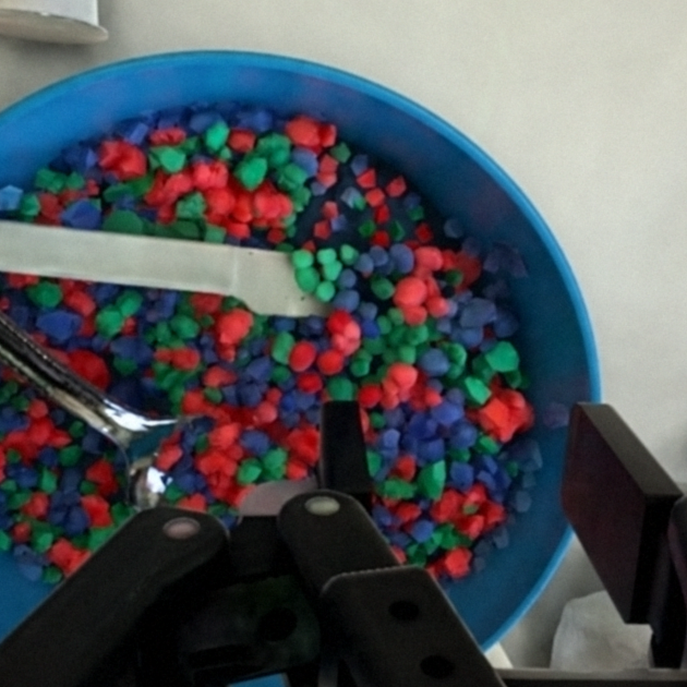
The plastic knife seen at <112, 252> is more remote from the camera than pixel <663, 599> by 0.073 meters.
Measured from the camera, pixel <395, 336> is 0.235 meters away.
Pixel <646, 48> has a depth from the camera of 0.259 meters.
